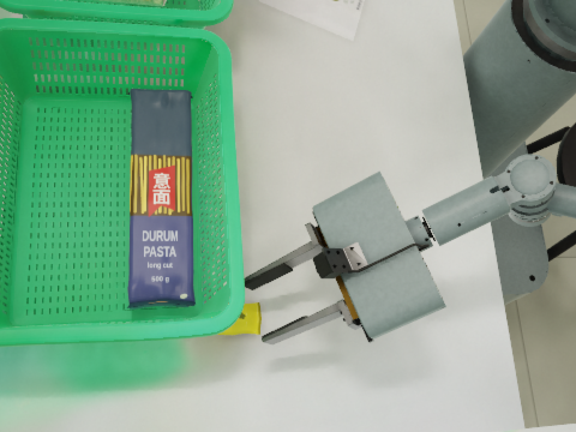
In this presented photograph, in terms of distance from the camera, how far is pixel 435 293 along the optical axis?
65.2 centimetres

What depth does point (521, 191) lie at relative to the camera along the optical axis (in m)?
0.665

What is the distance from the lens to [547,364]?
64.27 inches

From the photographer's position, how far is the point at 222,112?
0.749m

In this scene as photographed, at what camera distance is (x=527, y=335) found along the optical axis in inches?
64.95

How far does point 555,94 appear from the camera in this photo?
90.4 centimetres

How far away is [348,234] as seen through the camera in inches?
27.40

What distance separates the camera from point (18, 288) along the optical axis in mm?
742

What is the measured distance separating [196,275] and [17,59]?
31.3 centimetres

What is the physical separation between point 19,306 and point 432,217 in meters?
0.445

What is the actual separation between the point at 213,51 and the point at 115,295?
0.977 ft

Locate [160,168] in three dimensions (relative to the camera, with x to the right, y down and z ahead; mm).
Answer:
(-145, -54, 779)

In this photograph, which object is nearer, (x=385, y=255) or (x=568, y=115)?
(x=385, y=255)

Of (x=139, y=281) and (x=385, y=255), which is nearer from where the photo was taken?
(x=385, y=255)

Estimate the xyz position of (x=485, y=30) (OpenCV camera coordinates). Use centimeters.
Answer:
(28.2, -26.5, 95.0)

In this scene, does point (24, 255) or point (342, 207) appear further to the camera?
point (24, 255)

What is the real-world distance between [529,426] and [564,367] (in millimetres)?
181

